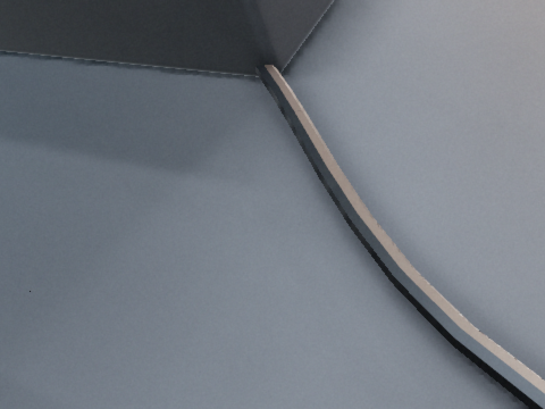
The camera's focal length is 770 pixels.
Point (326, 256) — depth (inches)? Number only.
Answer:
7.7
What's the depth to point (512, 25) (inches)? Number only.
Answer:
9.4
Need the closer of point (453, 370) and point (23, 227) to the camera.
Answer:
point (453, 370)
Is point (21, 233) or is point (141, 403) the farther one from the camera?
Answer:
point (21, 233)
